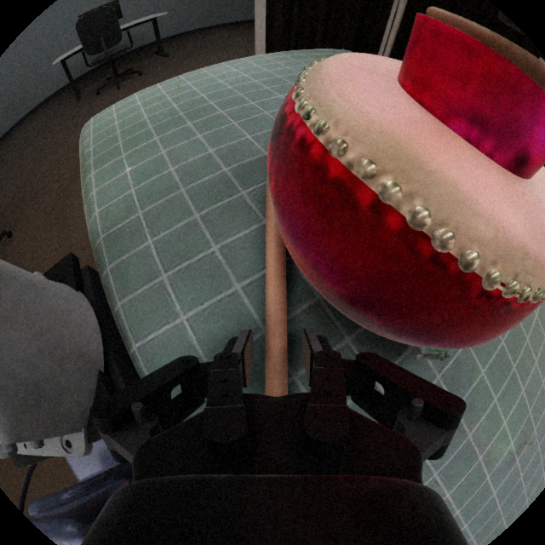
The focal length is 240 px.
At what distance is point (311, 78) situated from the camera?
0.313 feet

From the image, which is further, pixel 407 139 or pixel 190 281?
pixel 190 281

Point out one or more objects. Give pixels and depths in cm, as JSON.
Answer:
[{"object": "red tape roll", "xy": [462, 99], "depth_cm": 5.9}]

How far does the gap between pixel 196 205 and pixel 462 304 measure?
21.2 cm

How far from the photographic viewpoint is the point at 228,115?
27.0cm

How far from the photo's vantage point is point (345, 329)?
169 millimetres

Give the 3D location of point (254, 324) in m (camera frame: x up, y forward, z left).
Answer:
(-0.038, 0.169, 0.013)

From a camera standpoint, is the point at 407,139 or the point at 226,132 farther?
the point at 226,132

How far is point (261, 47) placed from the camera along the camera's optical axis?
0.57 meters

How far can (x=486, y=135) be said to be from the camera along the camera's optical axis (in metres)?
0.06

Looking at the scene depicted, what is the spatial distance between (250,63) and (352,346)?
1.761ft

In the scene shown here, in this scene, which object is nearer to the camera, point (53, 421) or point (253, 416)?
point (253, 416)

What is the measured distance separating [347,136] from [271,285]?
0.11 metres

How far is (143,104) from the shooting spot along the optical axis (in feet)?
0.98

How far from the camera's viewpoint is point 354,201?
3.21 inches

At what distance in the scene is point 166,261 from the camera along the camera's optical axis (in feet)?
0.61

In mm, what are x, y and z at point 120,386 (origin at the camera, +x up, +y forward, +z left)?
(-90, 148, 121)

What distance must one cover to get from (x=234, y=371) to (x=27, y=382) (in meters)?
0.13
